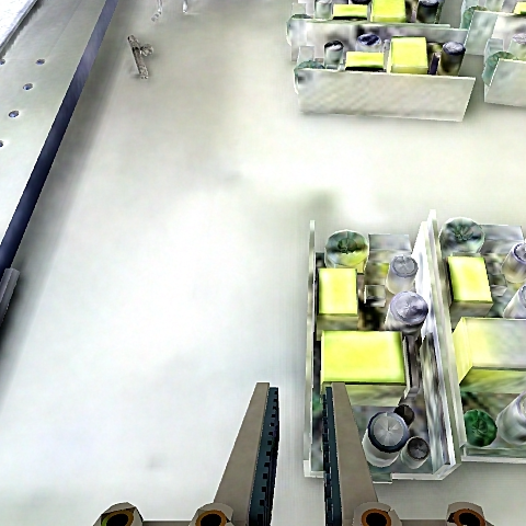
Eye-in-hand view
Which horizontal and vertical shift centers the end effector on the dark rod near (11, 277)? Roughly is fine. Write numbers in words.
left by fourteen centimetres, up by two centimetres
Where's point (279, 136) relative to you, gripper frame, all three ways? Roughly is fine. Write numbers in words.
left by two centimetres, up by nine centimetres, forward by sixteen centimetres
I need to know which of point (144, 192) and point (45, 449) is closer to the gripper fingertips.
point (45, 449)
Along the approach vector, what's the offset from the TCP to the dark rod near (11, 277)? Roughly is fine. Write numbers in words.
seven centimetres
